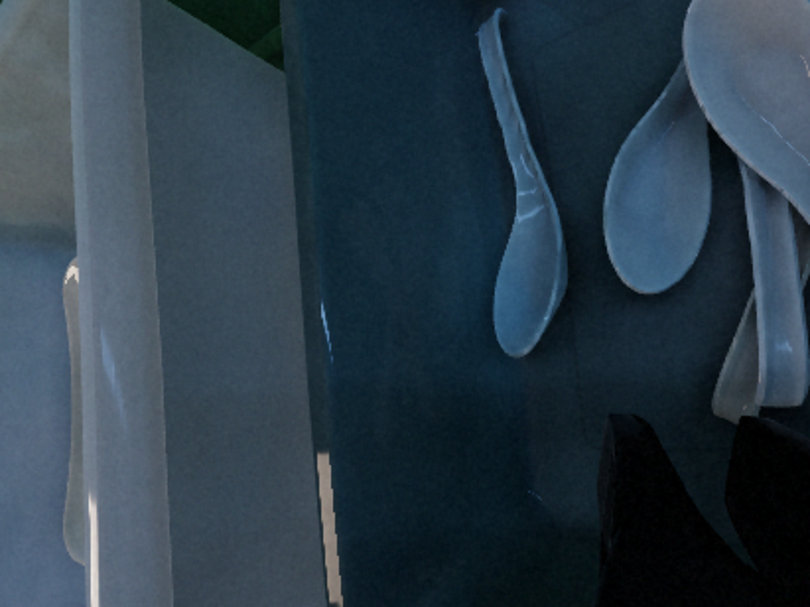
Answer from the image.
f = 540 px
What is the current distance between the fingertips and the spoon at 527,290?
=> 12.1 cm
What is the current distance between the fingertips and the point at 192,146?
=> 21.4 cm
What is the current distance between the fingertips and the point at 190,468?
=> 16.9 cm
